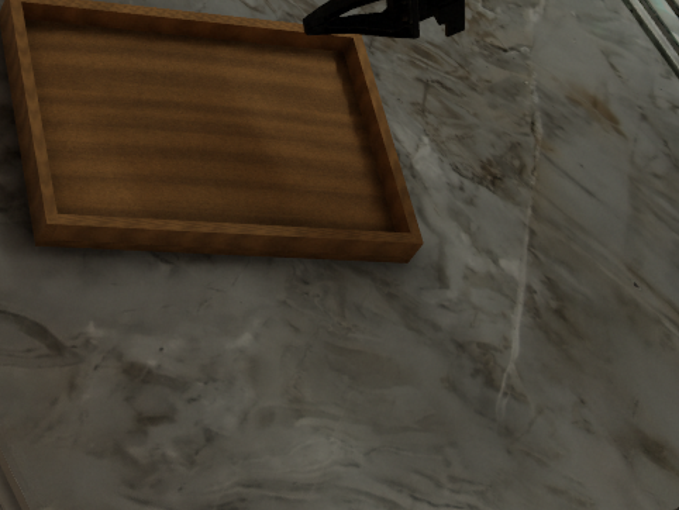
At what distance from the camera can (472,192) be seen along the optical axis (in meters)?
1.306

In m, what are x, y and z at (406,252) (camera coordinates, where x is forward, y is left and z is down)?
(1.226, -0.046, -0.001)

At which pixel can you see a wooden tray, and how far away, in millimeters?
(30, 10), 1200 millimeters

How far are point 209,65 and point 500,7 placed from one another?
297mm

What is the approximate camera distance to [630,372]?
49.97 inches

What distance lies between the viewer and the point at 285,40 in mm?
1292

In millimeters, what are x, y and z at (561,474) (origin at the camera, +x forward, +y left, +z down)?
(1190, -147, 146)

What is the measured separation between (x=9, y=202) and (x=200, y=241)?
0.413ft

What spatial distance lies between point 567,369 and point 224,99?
1.000 ft

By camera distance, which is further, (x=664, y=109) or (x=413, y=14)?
(x=664, y=109)

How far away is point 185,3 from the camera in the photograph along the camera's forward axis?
129.1cm

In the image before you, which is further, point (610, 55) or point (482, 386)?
point (610, 55)

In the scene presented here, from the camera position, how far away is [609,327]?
1286 millimetres

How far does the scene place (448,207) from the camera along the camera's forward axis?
128.6 cm

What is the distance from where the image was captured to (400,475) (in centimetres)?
113.3

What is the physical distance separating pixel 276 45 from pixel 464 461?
0.341 meters

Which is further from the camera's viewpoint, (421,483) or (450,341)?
(450,341)

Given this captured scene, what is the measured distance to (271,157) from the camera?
1230 mm
